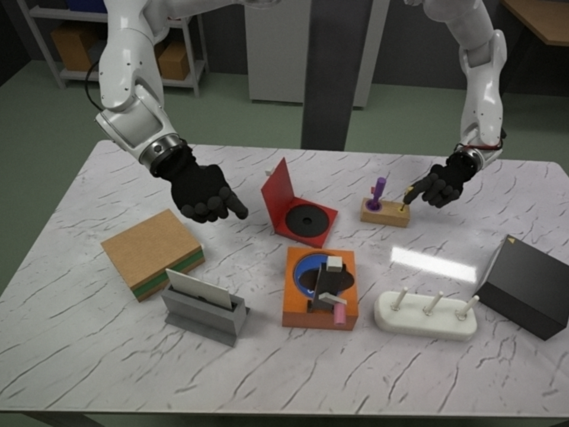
- Is the orange box at (304, 312) more distant from the camera than 10 inches?
A) No B) Yes
- B
- Is the black box at (504, 283) more distant from the camera than 49 inches?
A) Yes B) No
- B
- Is the carton at (149, 238) more distant from the camera than 19 inches?
A) No B) Yes
- B
- Is the case at (312, 230) more distant from the camera than 80 inches?
A) No B) Yes
- A
